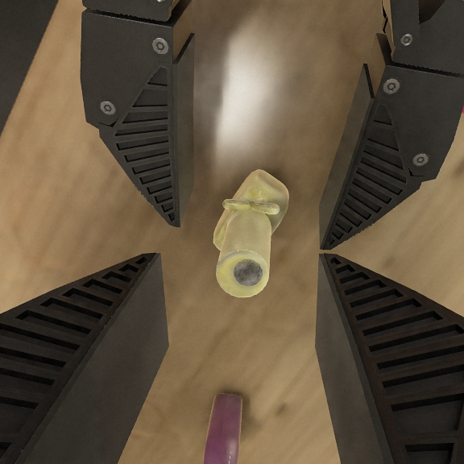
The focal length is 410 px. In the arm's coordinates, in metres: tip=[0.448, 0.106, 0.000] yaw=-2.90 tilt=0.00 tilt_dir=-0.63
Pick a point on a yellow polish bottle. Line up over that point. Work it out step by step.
Yellow polish bottle: pixel (265, 191)
Spot straight below the gripper: (244, 276)
Gap right in the picture ≈ 0.006 m
Gap up in the picture ≈ 0.015 m
Picture right, in the arm's axes = (cos(yaw), sin(yaw)) = (cos(-2.90), sin(-2.90)) = (-0.971, -0.239)
Picture up, in the arm's axes = (-sin(yaw), cos(yaw)) = (0.239, -0.971)
Move = gap right · picture right + gap up · picture up = 0.006 · (-0.971, -0.239) + 0.015 · (0.239, -0.971) = (-0.002, -0.016) m
New position = tip + move = (0.448, 0.106) + (-0.002, -0.016) = (0.446, 0.090) m
Length of the move = √((-0.002)² + (-0.016)²) = 0.016 m
Already lined up (within 0.02 m)? 0.016 < 0.02, so yes
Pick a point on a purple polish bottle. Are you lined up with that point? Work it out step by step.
Purple polish bottle: pixel (225, 405)
Spot straight below the gripper: (244, 276)
Gap right in the picture ≈ -0.017 m
Gap up in the picture ≈ -0.110 m
Picture right, in the arm's axes = (cos(yaw), sin(yaw)) = (cos(-2.90), sin(-2.90)) = (-0.971, -0.239)
Picture up, in the arm's axes = (-sin(yaw), cos(yaw)) = (0.239, -0.971)
Move = gap right · picture right + gap up · picture up = -0.017 · (-0.971, -0.239) + (-0.110) · (0.239, -0.971) = (-0.010, 0.111) m
New position = tip + move = (0.448, 0.106) + (-0.010, 0.111) = (0.438, 0.217) m
Length of the move = √((-0.010)² + 0.111²) = 0.111 m
Lined up (within 0.02 m)? 0.111 ≥ 0.02, so no
